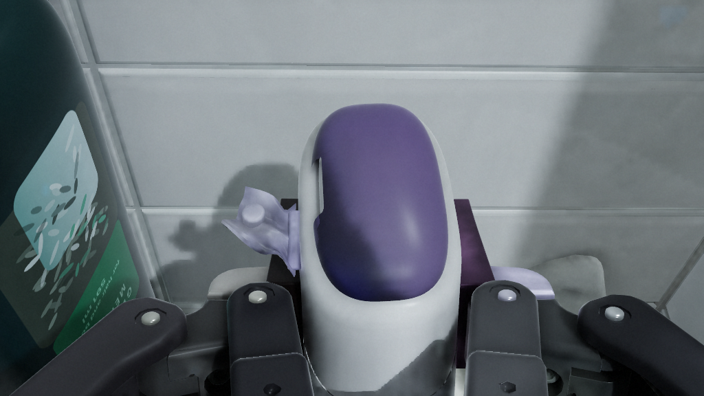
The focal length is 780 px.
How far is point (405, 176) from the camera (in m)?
0.137
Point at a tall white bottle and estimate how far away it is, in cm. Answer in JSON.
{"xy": [390, 244], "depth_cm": 13.0}
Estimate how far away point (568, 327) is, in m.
0.140
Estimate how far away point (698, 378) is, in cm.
12.0
